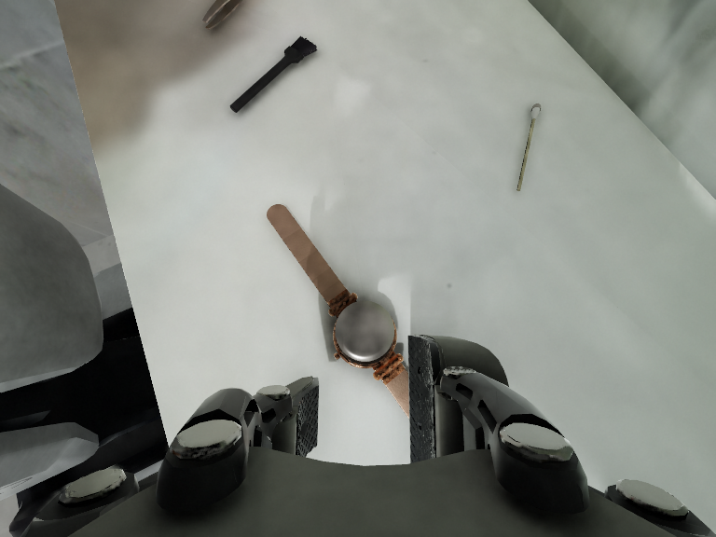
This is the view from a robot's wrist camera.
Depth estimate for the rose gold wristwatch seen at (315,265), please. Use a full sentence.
In camera coordinates, the rose gold wristwatch seen at (315,265) has a depth of 0.149 metres.
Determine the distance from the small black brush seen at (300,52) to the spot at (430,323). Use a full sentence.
The spot at (430,323) lies at a distance from the small black brush seen at (300,52) of about 0.205 metres.
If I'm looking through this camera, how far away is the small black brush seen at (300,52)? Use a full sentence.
From the look of it, the small black brush seen at (300,52) is 0.188 metres from the camera.
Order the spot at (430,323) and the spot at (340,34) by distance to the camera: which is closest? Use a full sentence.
Weighing the spot at (430,323) against the spot at (340,34) for camera distance, the nearer is the spot at (430,323).
